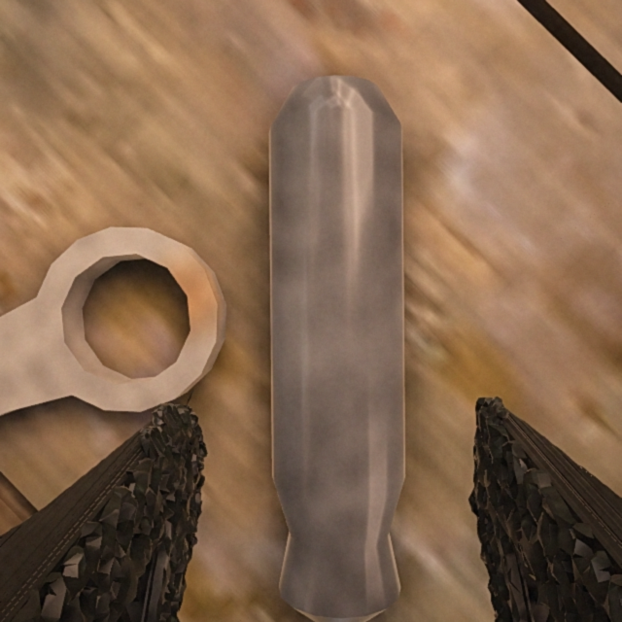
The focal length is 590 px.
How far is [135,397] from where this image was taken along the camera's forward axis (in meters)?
0.11

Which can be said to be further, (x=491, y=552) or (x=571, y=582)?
(x=491, y=552)

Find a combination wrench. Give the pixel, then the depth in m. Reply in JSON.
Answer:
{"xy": [46, 325], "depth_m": 0.112}

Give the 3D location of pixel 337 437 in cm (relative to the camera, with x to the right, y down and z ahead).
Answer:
(0.4, 2.0, 9.5)

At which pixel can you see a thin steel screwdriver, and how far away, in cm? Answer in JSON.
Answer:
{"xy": [316, 365], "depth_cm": 9.6}

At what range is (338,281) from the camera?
0.10 meters

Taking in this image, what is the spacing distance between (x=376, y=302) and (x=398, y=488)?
3.2cm

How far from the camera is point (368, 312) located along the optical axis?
96 millimetres

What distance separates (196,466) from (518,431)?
0.167 feet

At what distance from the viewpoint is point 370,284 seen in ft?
0.32

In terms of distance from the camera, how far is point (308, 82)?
0.10 meters

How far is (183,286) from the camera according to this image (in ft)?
0.36

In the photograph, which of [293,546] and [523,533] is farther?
[293,546]

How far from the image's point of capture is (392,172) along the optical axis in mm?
99

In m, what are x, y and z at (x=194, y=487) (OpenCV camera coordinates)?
(-0.019, 0.029, 0.098)

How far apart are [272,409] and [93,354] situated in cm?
4.1

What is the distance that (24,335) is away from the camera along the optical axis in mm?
113

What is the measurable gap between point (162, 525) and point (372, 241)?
5.3cm
